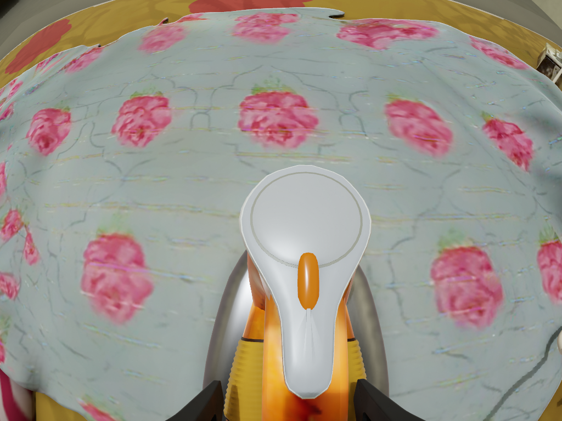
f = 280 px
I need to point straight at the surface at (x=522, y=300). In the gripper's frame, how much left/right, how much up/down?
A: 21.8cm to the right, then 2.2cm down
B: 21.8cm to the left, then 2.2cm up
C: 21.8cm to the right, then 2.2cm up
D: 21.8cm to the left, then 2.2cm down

A: 21.8cm to the right, then 2.2cm down

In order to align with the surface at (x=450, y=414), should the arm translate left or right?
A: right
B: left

A: right

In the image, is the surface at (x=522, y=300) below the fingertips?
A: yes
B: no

B: no

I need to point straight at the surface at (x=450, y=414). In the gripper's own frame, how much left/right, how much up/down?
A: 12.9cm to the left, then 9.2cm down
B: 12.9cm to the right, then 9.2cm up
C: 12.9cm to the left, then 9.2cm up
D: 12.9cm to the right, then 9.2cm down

D: 12.9cm to the right, then 9.2cm down

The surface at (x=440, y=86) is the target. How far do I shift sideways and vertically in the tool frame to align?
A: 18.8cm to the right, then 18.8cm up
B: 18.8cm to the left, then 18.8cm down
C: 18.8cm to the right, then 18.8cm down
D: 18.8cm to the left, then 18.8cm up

A: 18.8cm to the right, then 18.8cm up

